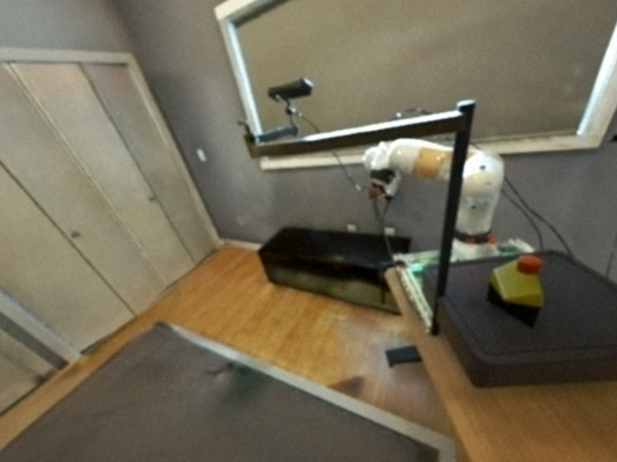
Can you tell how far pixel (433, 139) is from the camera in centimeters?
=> ~130.4 cm.
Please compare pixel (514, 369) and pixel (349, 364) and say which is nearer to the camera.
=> Pixel (514, 369).
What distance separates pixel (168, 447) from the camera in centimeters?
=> ~77.8 cm.
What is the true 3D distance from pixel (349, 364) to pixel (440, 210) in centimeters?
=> ~117.0 cm.
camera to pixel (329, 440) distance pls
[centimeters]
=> ~71.8 cm.
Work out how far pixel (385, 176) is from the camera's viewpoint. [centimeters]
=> ~88.6 cm.
